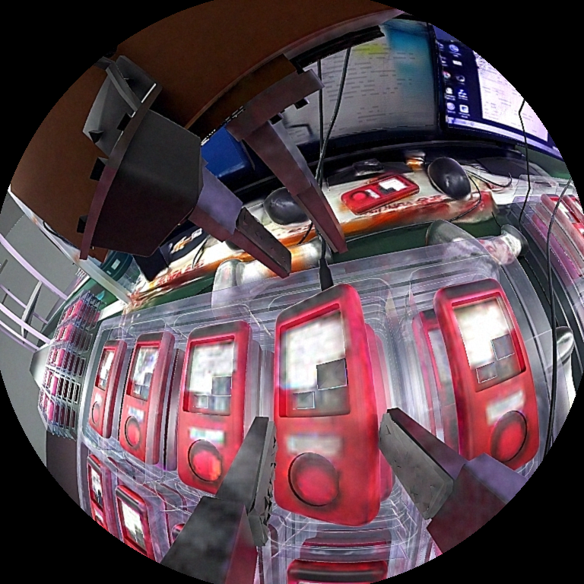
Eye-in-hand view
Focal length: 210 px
[INFO] closer to camera (the black mouse at 460,185 vs the clear plastic tray at 68,357): black mouse
[INFO] the spot at pixel 313,104 camera depth (millimetres): 211
[INFO] depth at the spot at pixel 402,129 (millimetres): 232
[INFO] farther-by the spot at pixel 336,75 vs the spot at pixel 134,137 (millimetres): 147
[INFO] true distance the clear plastic tray at 68,357 to the black mouse at 460,185 (millimetres): 883
[INFO] the spot at pixel 208,350 depth estimate (millimetres): 128
[INFO] the spot at pixel 204,390 distance from viewpoint (millimetres): 112
